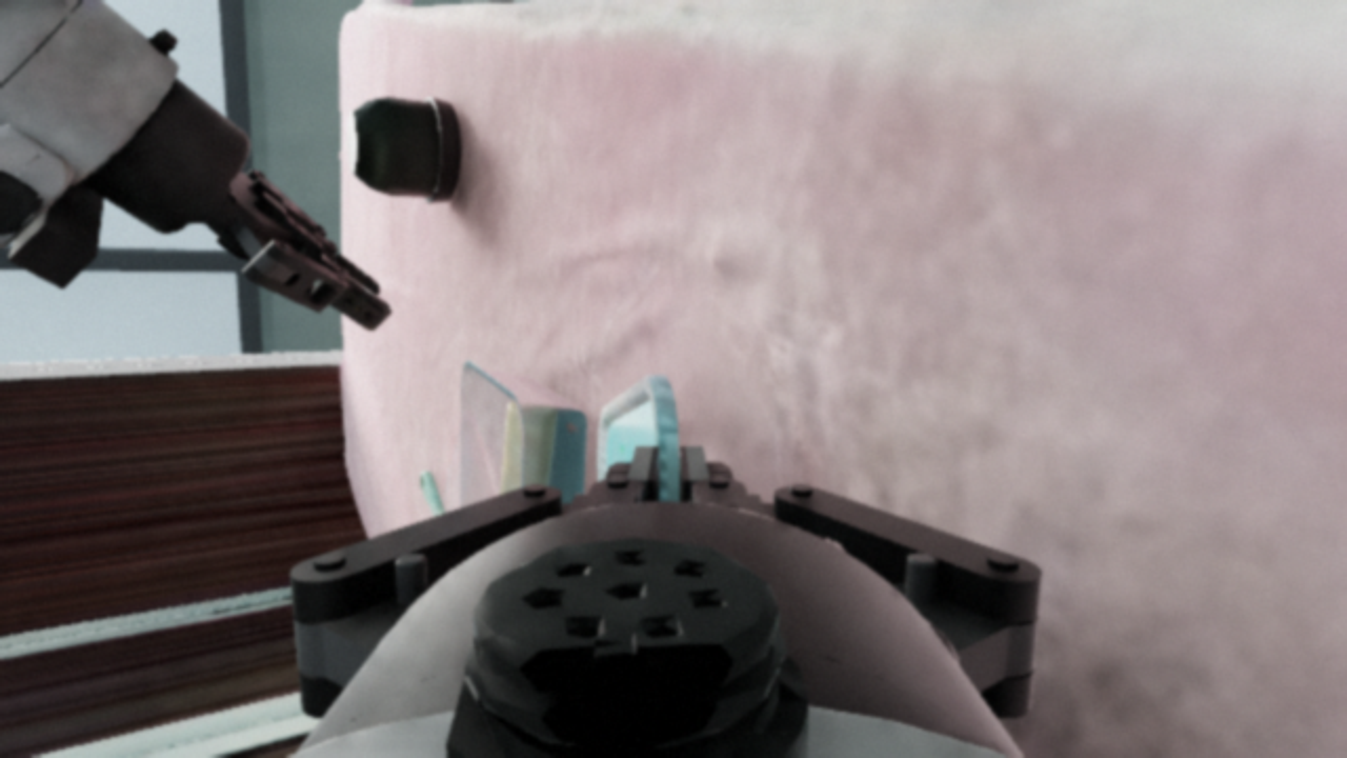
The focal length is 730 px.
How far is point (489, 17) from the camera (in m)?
0.500
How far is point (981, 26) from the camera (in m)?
0.184
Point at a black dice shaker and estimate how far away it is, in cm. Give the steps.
Location: (407, 146)
Edges: (393, 96), (393, 195)
Size in the image = 195 - 96 = 99 px
True size ≈ 7.3 cm
Distance from the camera = focal length * true size / size in the image = 730 * 7.3 / 99 = 53.8 cm
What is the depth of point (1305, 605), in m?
0.136
